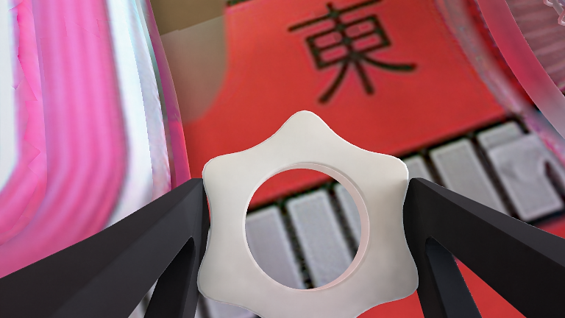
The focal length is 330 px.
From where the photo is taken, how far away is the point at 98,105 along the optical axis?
0.13 metres

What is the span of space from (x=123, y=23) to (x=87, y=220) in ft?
0.30

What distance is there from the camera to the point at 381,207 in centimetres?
7.9

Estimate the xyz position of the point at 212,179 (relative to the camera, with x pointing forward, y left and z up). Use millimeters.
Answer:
(80, 17, -5)

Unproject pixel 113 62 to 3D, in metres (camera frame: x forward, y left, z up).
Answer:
(0.138, 0.071, 0.040)

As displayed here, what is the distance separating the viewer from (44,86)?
0.12 meters

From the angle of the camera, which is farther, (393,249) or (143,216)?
(393,249)

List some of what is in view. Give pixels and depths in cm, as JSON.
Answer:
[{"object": "white plastic locking nut", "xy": [381, 248], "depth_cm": 7.7}]

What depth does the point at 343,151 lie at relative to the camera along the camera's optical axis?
0.271 feet

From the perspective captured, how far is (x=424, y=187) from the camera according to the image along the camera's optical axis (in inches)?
2.88

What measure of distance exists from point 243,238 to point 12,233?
84 mm

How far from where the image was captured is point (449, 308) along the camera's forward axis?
66mm

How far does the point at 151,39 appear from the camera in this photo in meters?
0.16

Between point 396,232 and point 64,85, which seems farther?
point 64,85

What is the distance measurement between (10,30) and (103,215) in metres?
0.08

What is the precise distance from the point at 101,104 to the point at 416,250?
12.1cm

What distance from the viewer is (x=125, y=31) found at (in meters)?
0.15

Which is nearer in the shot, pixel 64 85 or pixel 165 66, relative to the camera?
pixel 64 85
